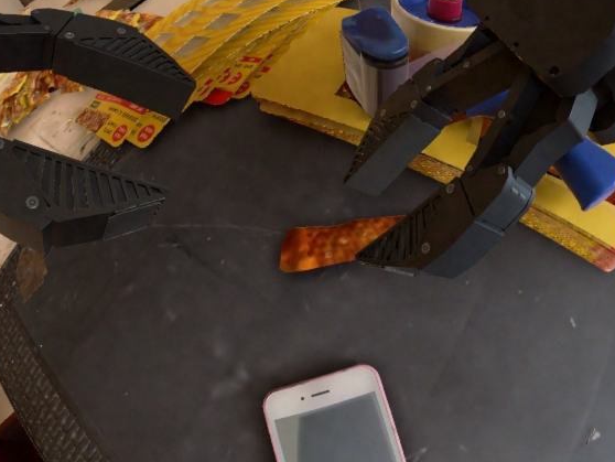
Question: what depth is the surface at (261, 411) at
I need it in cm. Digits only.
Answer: 19.2

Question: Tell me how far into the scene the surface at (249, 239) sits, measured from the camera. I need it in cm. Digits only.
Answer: 24.9

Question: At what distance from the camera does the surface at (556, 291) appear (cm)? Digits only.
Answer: 19.6

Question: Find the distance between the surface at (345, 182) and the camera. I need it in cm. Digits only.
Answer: 22.0

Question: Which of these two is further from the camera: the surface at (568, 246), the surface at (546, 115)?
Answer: surface at (568, 246)

